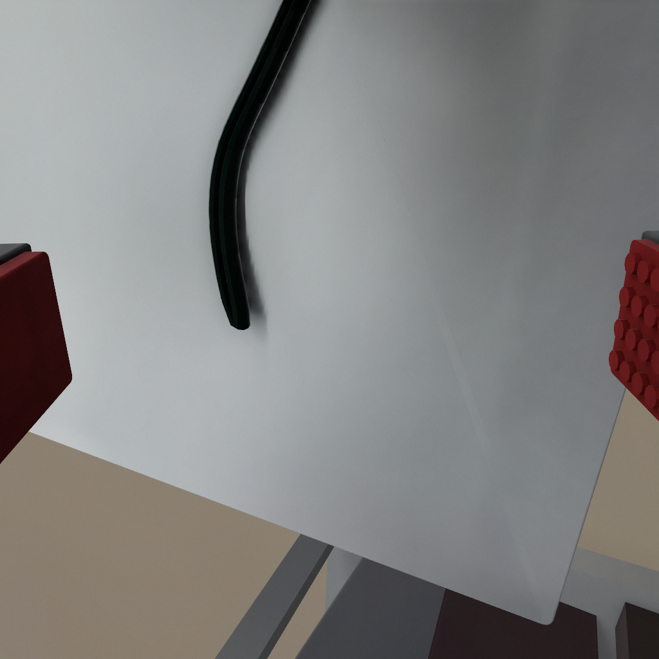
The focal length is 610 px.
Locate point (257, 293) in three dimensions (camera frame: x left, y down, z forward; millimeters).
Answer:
(31, -15, 262)

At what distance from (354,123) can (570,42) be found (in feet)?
0.24

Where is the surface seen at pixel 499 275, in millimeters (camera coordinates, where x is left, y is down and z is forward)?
(-60, -19, 217)

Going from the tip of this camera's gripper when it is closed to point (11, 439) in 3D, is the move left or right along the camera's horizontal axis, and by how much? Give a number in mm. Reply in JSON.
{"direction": "left", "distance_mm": 42}

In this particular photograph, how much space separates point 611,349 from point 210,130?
171 millimetres

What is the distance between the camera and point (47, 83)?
0.871ft

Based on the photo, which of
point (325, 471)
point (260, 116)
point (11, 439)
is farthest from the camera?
point (325, 471)

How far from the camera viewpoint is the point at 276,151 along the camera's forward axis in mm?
234

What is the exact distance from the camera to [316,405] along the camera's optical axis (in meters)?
0.27

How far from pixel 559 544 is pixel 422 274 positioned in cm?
12.4

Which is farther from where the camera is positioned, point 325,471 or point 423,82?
point 325,471

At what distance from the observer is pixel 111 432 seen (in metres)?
0.33

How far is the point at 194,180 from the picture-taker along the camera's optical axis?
0.25 m

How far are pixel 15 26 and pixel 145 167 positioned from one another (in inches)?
3.25

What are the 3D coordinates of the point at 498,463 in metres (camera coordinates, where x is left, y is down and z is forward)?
(-0.068, 0.054, 0.244)

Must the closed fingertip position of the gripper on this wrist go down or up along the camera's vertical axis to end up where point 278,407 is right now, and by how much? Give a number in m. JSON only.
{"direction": "down", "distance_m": 0.044}

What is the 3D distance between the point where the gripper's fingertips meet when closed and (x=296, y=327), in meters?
0.15

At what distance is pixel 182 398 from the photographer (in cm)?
30.3

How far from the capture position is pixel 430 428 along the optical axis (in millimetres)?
251

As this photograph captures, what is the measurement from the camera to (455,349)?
0.23 m

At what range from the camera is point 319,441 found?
27.7 cm

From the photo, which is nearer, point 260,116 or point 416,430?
point 260,116

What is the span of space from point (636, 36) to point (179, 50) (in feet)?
0.52

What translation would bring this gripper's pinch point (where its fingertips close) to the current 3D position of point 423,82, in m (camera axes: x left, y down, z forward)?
(-0.030, -0.075, 0.097)

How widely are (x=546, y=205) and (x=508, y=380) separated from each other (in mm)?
67

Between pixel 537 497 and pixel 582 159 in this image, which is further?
pixel 537 497

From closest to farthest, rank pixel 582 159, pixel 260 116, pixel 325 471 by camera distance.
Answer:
1. pixel 582 159
2. pixel 260 116
3. pixel 325 471
